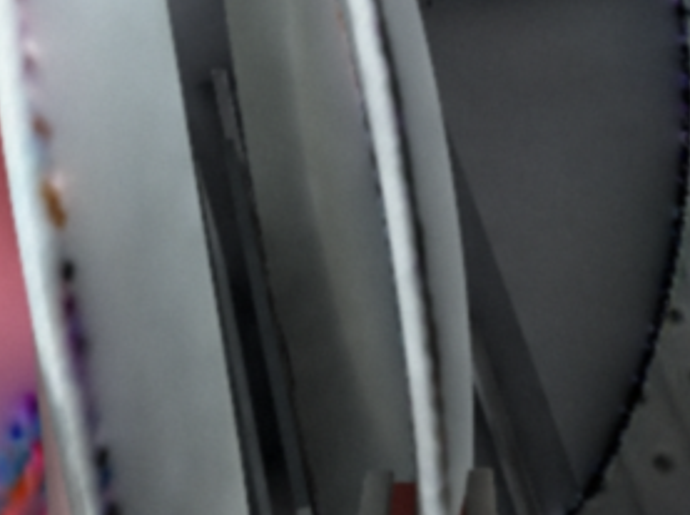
the white plate @ (163,404)-the point at (676,374) closer to camera: the white plate @ (163,404)
camera-to-point at (150,6) distance: 4.4 inches
camera range to the point at (599,307): 10.1 inches
depth reading for the point at (683,255): 10.4 inches
